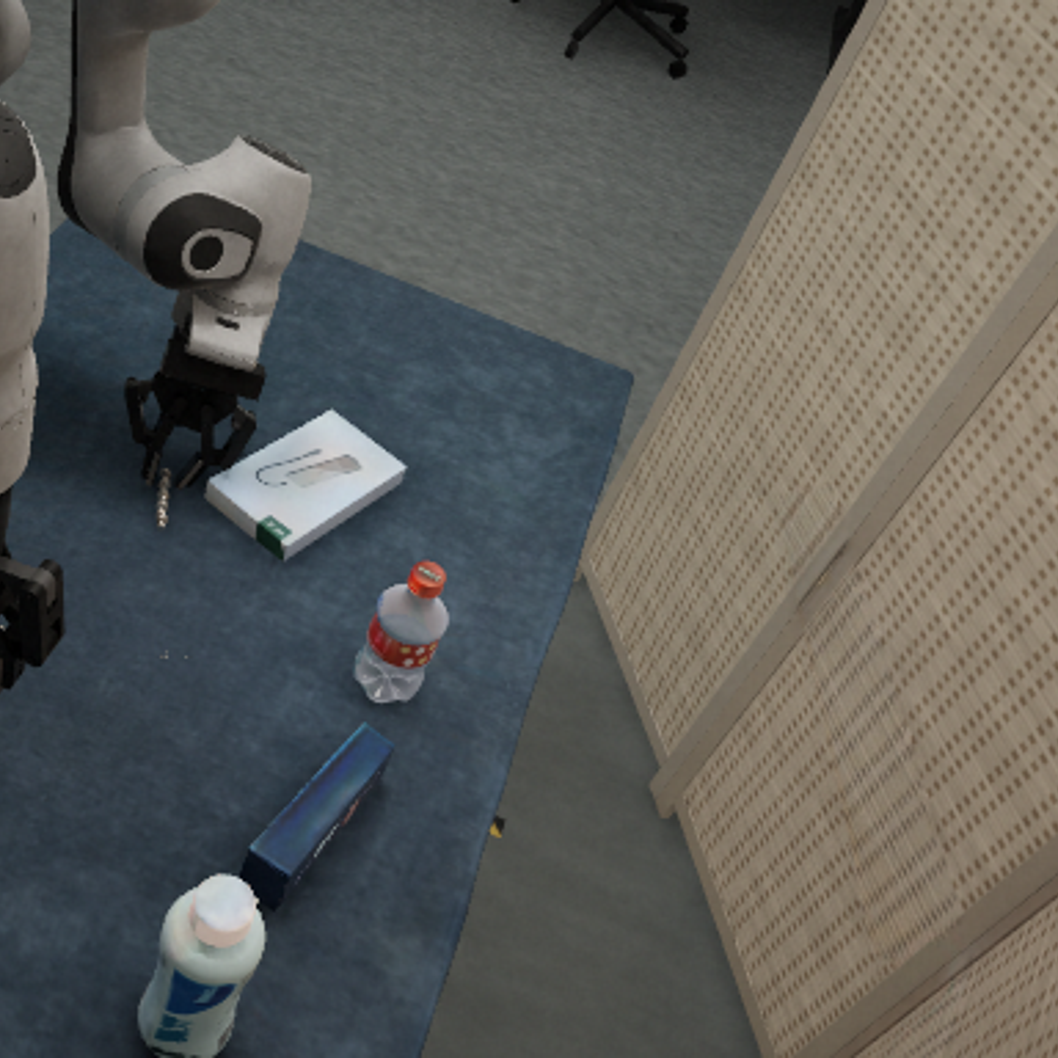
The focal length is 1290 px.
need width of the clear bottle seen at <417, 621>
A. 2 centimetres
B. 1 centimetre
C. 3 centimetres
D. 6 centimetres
D. 6 centimetres
